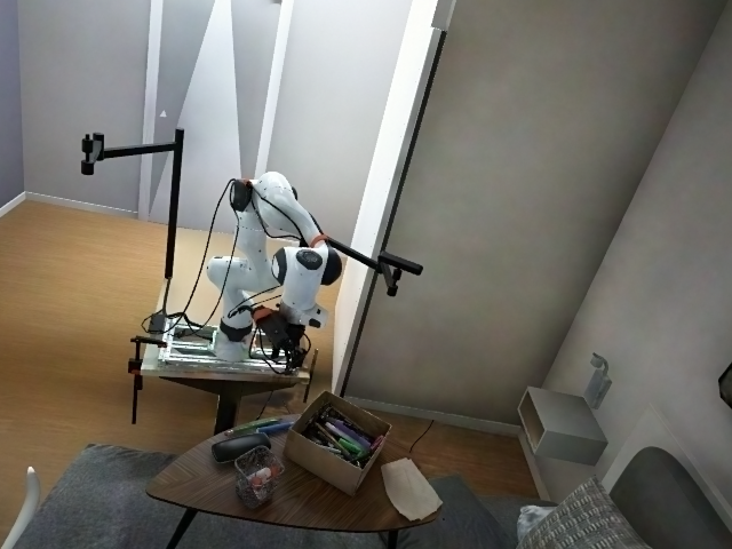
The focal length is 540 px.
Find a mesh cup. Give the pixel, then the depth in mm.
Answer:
(248, 496), 1317 mm

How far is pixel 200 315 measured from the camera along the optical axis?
90.12 inches

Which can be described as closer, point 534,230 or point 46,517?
point 46,517

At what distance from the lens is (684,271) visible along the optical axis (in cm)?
217.9

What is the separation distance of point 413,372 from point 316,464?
167.6cm

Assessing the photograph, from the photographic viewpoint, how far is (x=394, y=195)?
8.551 ft

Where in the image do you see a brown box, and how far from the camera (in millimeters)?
(303,451), 1462 millimeters

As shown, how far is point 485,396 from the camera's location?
10.429 feet

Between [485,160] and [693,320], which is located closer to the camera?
[693,320]

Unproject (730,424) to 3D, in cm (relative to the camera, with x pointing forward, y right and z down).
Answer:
(180.3, 120.5, 49.8)

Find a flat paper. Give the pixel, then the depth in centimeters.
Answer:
(412, 500), 148.4 centimeters

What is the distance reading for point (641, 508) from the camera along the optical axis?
5.663ft

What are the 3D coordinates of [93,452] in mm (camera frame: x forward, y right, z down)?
(1953, -983, 641)

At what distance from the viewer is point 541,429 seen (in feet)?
8.013

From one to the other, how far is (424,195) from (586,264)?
0.936m

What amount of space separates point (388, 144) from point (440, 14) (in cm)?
78.1

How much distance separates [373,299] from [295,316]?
151.2 cm

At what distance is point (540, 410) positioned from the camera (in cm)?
251.7

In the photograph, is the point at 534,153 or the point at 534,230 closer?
the point at 534,153

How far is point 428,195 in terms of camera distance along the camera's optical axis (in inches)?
102.98
